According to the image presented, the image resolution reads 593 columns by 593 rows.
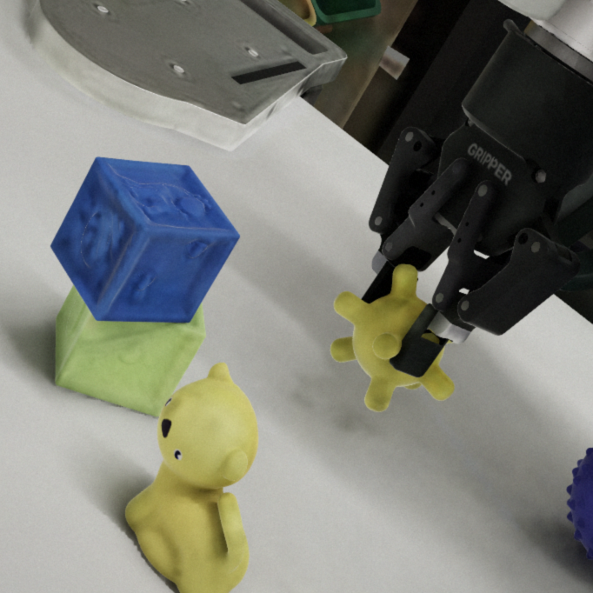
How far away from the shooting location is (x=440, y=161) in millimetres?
840

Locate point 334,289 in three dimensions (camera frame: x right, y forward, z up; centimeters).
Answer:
(2.3, 96.6, 0.4)

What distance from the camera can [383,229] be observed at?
33.57 inches

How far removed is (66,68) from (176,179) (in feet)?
0.962

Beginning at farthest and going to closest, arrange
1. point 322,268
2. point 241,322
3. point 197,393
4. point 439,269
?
point 439,269, point 322,268, point 241,322, point 197,393

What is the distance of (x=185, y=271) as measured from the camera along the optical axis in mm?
728

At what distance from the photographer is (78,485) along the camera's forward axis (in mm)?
710

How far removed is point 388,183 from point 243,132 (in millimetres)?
207

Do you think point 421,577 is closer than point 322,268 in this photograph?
Yes

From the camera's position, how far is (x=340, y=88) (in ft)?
8.116

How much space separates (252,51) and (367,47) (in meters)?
1.319

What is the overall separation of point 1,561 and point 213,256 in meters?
0.168

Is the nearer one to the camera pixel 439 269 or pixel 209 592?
pixel 209 592

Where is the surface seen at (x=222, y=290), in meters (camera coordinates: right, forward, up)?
(-0.041, 0.902, 0.003)

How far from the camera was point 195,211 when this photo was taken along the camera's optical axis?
0.724 meters

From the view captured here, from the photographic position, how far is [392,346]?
0.807m

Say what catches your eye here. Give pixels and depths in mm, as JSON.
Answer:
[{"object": "blue cube", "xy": [129, 211], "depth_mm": 700}, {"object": "yellow knobbed toy", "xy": [389, 311], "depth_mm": 827}, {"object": "grey metal plate", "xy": [133, 63], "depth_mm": 1030}]

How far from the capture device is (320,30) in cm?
242.5
